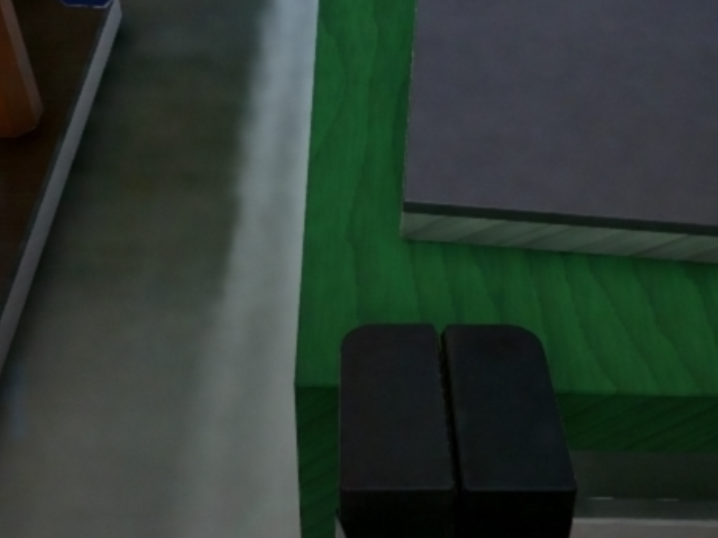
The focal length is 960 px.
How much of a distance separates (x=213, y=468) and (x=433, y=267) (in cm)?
8.4

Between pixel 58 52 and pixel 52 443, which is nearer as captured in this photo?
pixel 52 443

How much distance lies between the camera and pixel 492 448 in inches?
2.64

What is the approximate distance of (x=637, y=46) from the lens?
0.447 feet

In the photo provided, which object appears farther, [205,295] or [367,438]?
[205,295]

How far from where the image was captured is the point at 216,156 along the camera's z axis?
23.8 cm

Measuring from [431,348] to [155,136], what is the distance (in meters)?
0.180

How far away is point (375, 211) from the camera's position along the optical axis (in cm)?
12.4

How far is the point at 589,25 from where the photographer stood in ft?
0.456

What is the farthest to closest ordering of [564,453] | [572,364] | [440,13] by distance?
[440,13] → [572,364] → [564,453]

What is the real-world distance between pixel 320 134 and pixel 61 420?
91 millimetres

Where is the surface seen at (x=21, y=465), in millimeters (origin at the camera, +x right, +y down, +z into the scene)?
(-64, 37, 182)

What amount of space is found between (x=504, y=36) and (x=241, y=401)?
0.305ft

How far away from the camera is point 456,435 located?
69 mm

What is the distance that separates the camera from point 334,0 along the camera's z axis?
0.502 ft

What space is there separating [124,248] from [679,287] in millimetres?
137

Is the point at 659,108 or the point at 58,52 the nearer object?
the point at 659,108

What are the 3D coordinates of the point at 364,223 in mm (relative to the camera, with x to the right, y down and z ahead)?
(1, -6, 122)

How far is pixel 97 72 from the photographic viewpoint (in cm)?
24.9

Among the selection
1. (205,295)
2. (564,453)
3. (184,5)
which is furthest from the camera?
(184,5)

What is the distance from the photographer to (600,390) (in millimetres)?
107

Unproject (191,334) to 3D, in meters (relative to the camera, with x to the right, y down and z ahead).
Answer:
(-0.035, 0.014, 0.203)
